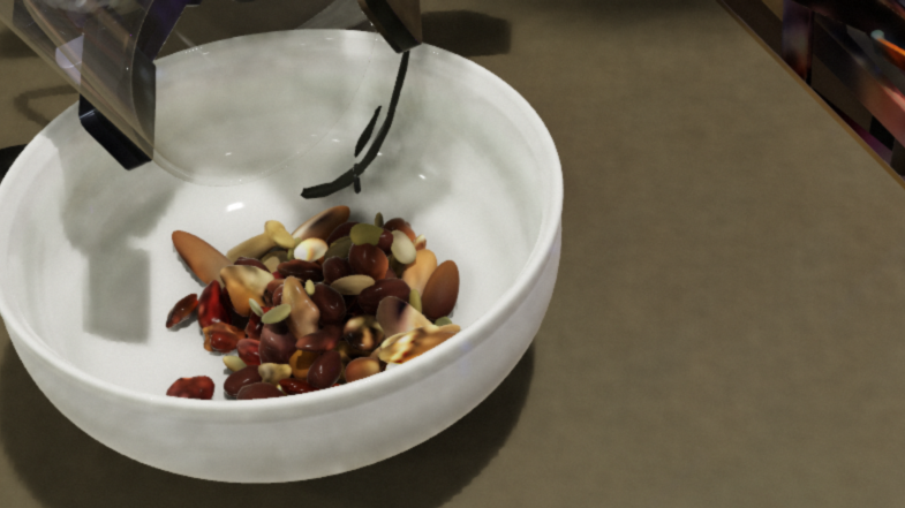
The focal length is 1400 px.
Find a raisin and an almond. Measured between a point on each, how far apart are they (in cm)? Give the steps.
Raisin: at (316, 339), depth ≈ 40.7 cm
Almond: at (445, 292), depth ≈ 42.1 cm
Difference in the image plane ≈ 4.1 cm
Depth difference = 42.1 - 40.7 = 1.4 cm
Straight-line distance = sqrt(difference in the image plane^2 + depth difference^2) = sqrt(4.1^2 + 1.4^2) = 4.3 cm
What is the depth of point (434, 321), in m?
0.426
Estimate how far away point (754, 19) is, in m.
2.141
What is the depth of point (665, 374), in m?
0.422
